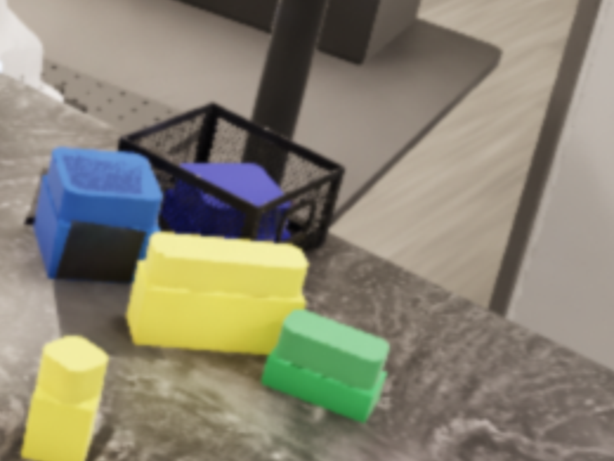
> distance camera the small yellow block @ <60, 421>
87 cm.
> Estimate depth: the black mesh tray @ <206, 126>.
119 cm.
> The point at <211, 67> is how far from the camera?
185 cm.
> Please tell me whether the point at <553, 126> or the point at <577, 367> is farther from the camera.
The point at <553, 126>.
